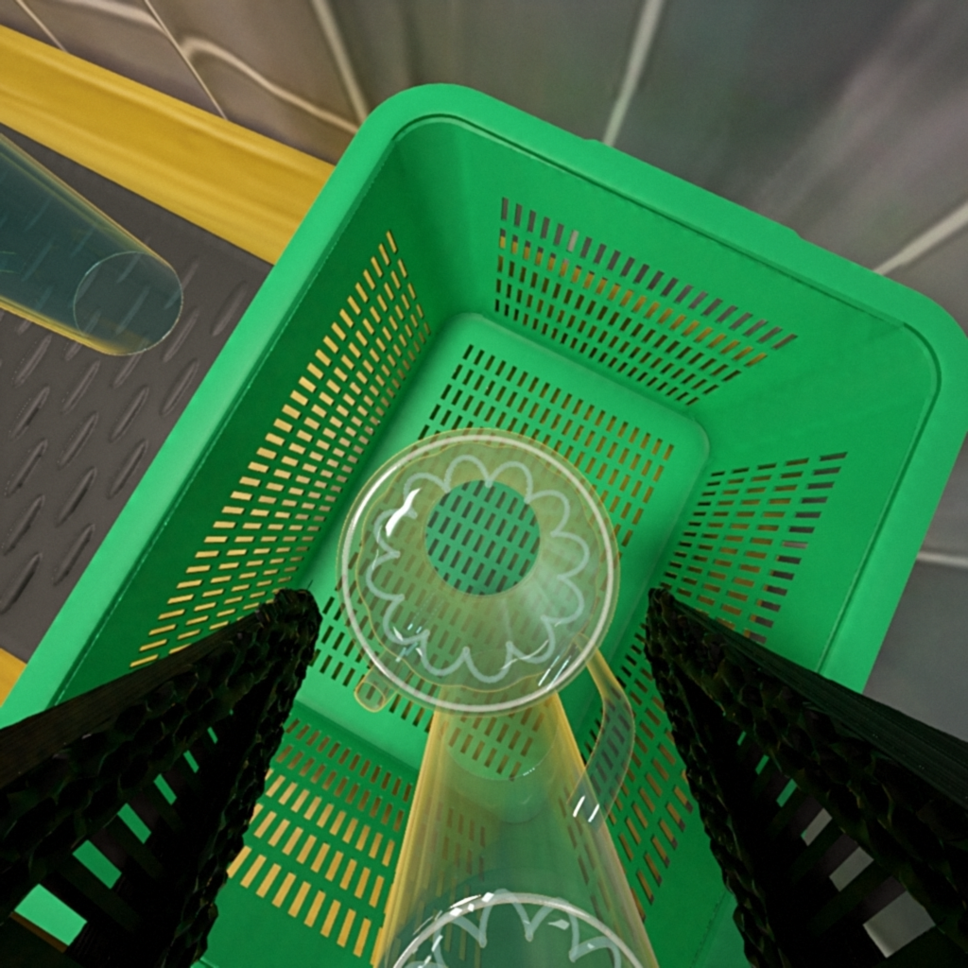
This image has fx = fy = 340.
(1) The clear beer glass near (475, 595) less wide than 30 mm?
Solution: nope
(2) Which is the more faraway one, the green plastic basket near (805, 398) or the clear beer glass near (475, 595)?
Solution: green plastic basket
